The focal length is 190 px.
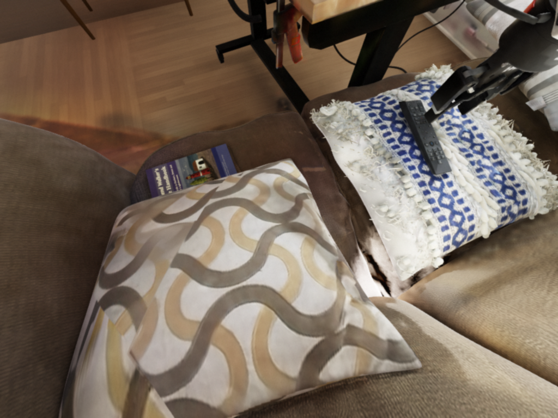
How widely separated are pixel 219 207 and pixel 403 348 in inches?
13.24

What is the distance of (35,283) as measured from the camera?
270mm

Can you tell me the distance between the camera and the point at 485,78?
0.844ft

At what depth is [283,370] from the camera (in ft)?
0.720

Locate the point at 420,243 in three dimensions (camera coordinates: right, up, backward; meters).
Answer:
(0.278, -0.067, -0.369)

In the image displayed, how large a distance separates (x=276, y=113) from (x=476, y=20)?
180.2 centimetres

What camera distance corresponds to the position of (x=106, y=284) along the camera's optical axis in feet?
0.957

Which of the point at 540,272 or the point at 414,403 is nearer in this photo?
the point at 414,403

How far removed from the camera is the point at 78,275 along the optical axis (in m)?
0.321

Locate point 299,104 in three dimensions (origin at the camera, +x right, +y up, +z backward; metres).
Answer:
(0.124, 0.621, -1.112)

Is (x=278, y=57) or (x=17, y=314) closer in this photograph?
(x=17, y=314)

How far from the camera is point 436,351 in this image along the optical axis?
0.259m

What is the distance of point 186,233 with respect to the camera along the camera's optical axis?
12.06 inches

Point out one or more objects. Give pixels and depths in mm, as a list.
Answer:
- black remote (436, 152): 386 mm

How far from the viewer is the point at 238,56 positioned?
142.0cm

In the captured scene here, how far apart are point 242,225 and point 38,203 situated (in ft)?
1.137

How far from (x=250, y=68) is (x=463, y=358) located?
67.76 inches

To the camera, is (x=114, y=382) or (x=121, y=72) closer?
(x=114, y=382)
